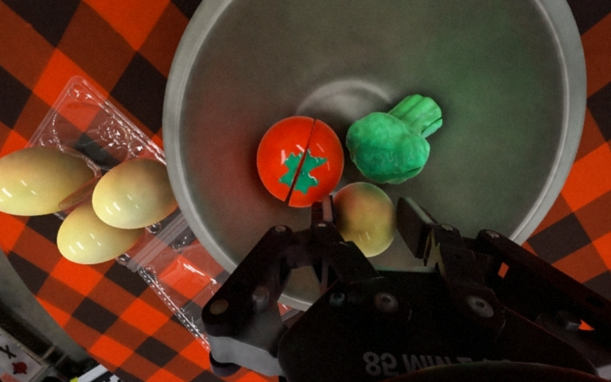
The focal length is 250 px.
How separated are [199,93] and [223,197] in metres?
0.062

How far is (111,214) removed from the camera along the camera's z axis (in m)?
0.145

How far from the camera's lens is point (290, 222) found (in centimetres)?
19.4

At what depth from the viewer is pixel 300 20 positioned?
0.433 ft

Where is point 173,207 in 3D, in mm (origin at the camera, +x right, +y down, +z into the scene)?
(-94, 12, 179)

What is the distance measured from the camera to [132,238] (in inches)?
7.33

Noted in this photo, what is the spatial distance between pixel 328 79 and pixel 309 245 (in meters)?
0.118

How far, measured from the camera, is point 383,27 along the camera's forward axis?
14.3 centimetres

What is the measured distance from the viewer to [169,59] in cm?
17.6

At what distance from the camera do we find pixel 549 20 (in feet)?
0.323

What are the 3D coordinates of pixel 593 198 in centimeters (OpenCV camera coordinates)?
(23.2, 0.7, 20.4)

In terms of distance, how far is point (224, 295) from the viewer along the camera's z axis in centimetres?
8.1

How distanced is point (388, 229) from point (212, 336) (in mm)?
105

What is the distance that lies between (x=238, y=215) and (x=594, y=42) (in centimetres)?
25.4

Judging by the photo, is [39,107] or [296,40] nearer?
[296,40]

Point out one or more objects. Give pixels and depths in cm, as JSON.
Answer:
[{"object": "red tomato toy", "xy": [322, 179], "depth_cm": 15.9}, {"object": "egg", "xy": [120, 206], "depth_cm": 14.6}, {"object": "green broccoli toy", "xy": [395, 143], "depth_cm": 14.5}]

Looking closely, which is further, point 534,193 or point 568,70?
point 534,193

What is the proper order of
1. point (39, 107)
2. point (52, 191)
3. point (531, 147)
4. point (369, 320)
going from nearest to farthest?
1. point (369, 320)
2. point (531, 147)
3. point (52, 191)
4. point (39, 107)
